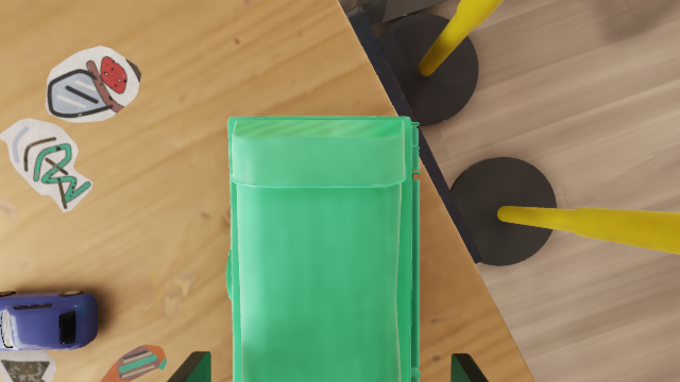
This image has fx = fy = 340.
[request] Move the jaws to point at the spot at pixel column 410, row 180: how far each way?
[reply] Right: 0.033m, then up: 0.072m.
[request] Along the hand's up/down axis, how far is the spot at pixel column 318, row 84 from the gripper's pointing line?
[reply] Up: 0.130m.
[request] fingers to the blue car near column 71, row 331 how far
[reply] 0.161m.
[request] How far ahead of the fingertips, in the direction they point, is the spot at pixel column 410, row 180?
[reply] 0.007m.
[request] Teleop check — nudging the hand 0.1m forward, would it still be short of the spot at pixel column 318, row 84?
[reply] No.
[request] Are my fingertips within 0.06m of the spot at pixel column 489, row 328?
[reply] No.
